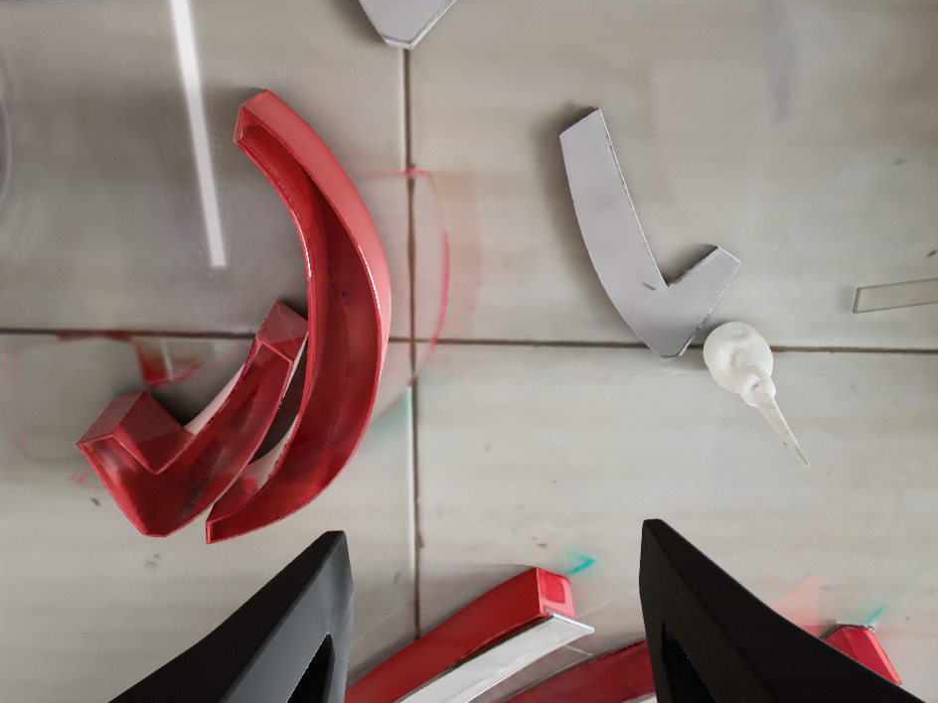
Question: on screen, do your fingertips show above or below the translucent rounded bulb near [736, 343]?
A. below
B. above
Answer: A.

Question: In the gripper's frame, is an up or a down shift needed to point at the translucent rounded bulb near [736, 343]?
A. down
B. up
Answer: A.

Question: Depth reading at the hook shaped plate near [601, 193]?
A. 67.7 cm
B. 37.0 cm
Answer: B.

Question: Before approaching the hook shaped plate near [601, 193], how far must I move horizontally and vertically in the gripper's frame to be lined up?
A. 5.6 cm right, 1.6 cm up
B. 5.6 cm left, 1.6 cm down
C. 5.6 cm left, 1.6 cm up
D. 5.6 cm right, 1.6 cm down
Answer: D.

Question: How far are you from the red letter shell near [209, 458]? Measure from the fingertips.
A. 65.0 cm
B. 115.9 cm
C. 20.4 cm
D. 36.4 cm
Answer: D.

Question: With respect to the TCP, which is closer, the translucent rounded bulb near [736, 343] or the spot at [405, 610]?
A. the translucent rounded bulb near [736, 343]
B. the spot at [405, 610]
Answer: A.

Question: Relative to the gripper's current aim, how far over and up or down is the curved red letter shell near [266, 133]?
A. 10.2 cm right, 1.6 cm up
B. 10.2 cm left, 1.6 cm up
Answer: B.

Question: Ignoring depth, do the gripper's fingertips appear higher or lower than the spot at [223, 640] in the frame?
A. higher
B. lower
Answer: A.

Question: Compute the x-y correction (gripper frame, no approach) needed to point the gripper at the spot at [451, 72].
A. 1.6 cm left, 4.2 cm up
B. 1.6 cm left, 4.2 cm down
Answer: A.

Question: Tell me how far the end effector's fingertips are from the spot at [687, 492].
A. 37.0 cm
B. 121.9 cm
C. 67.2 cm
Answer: A.

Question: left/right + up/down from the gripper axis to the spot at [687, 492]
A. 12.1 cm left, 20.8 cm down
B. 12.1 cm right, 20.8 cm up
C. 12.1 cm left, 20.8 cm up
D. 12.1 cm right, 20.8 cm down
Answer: D.

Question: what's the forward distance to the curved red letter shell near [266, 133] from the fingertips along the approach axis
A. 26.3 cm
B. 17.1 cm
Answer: A.

